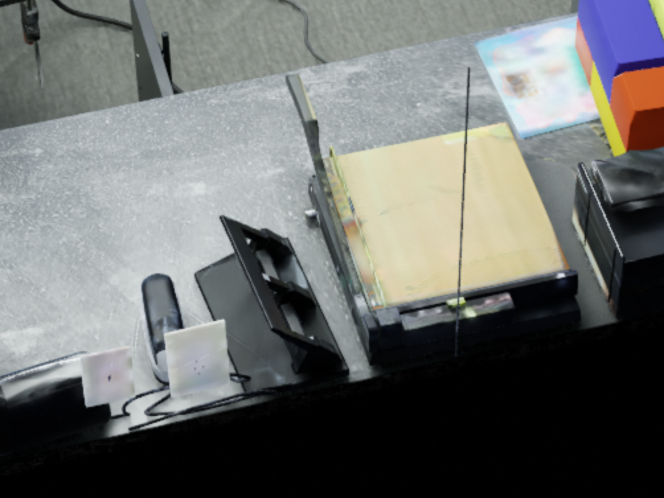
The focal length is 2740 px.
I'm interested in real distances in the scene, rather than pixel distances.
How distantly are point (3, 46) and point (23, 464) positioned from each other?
1849 mm

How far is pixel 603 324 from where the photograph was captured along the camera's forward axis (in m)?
3.97

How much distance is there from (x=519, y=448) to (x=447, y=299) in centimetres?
36.5

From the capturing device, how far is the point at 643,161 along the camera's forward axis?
400.9cm

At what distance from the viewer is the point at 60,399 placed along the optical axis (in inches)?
148.93

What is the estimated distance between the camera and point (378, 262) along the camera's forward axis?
3.98m

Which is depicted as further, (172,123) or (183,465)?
(172,123)

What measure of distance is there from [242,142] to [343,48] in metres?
1.35

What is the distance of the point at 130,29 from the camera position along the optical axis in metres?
5.55

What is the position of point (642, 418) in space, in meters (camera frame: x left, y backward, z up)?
(-0.474, -4.189, -0.259)

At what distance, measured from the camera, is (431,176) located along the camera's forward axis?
408.6 cm

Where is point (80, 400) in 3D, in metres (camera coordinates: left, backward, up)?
(0.349, -3.800, -0.211)

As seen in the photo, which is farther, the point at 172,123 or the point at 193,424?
the point at 172,123

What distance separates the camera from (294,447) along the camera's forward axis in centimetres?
399.6

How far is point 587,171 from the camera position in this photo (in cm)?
416.2

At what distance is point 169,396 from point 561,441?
0.65m
